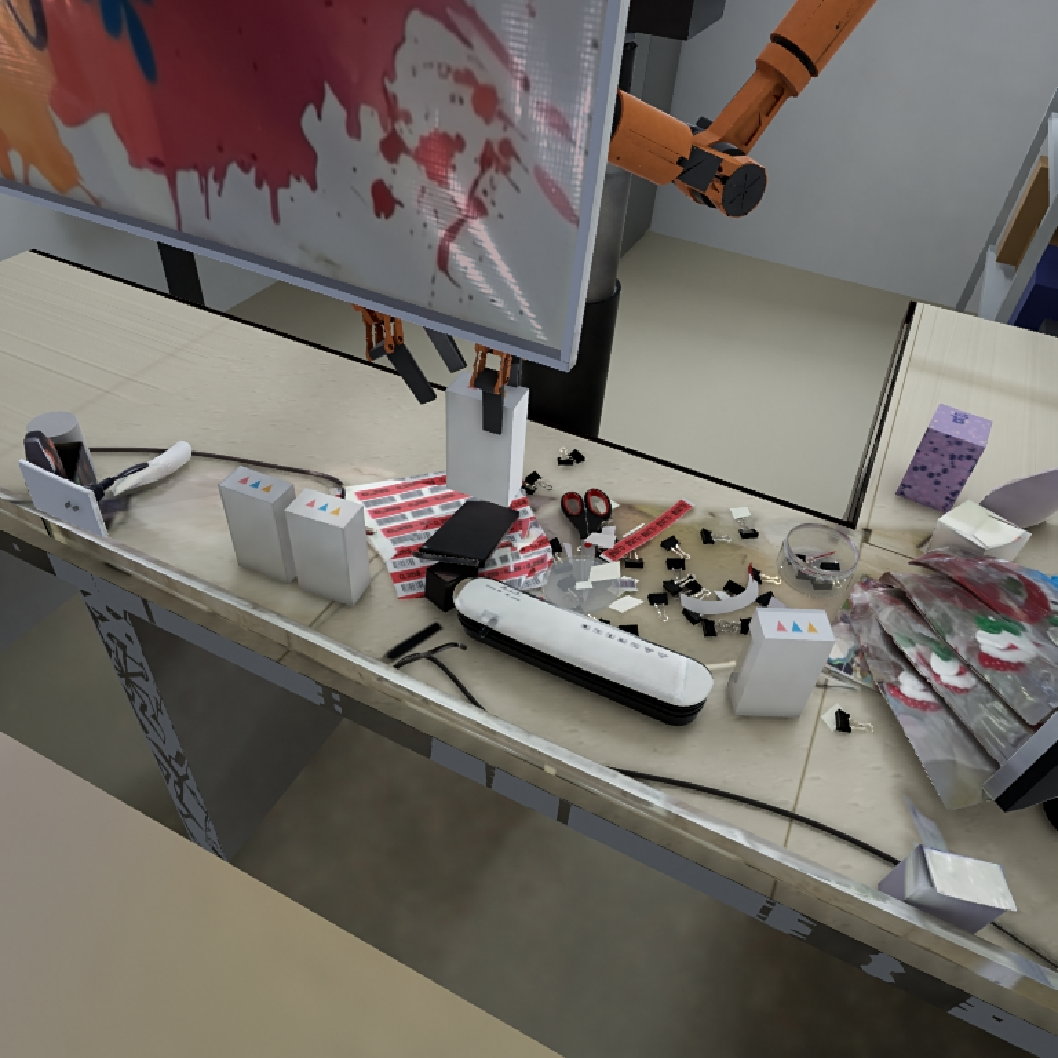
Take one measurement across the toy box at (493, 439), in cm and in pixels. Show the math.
Real span ≈ 8.9 cm
Endpoints: (446, 436), (524, 441)
Apparent span = √((524 - 446)² + (441 - 436)²) = 78 px
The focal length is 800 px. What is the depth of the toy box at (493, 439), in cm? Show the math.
Depth = focal length × real span / apparent span = 800 × 8.9 / 78 = 91.3 cm
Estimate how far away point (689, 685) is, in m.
0.89
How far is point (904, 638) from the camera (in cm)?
98.8
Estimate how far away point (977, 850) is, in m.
0.84
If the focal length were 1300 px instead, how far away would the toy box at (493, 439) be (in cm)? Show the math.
Depth = focal length × real span / apparent span = 1300 × 8.9 / 78 = 148.3 cm
